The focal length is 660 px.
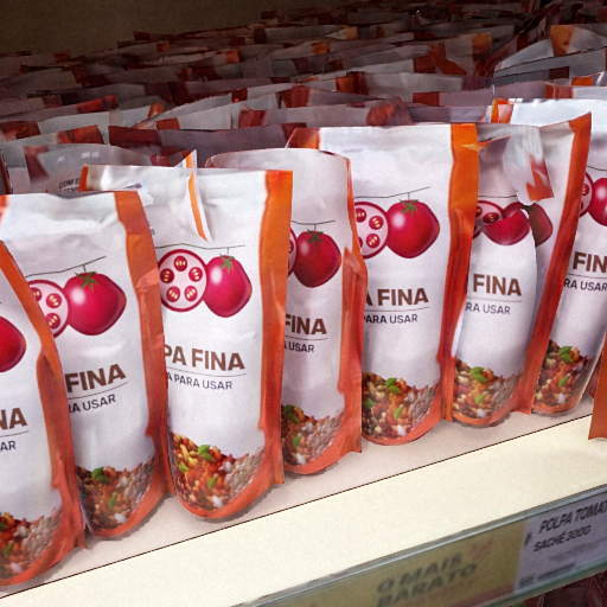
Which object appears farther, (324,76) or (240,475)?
(324,76)

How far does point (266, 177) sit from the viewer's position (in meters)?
0.299

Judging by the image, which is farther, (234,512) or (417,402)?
(417,402)

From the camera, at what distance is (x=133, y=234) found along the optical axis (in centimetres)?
30.3

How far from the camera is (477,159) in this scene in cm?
33.3

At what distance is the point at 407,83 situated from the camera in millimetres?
435

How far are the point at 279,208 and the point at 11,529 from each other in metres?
0.195

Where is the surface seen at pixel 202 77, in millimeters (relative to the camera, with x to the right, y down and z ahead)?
(-79, -176, 516)

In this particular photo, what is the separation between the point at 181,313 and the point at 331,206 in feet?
0.295

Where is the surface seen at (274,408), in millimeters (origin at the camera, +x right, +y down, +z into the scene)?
(-15, 54, 340)

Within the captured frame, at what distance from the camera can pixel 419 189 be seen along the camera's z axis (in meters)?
0.344

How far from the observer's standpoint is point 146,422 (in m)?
0.340

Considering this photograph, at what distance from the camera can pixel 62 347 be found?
313 mm

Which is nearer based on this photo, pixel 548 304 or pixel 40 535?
pixel 40 535

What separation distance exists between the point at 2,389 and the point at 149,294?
0.253 ft

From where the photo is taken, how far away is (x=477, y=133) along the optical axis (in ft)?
1.094

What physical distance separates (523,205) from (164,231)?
0.605 feet
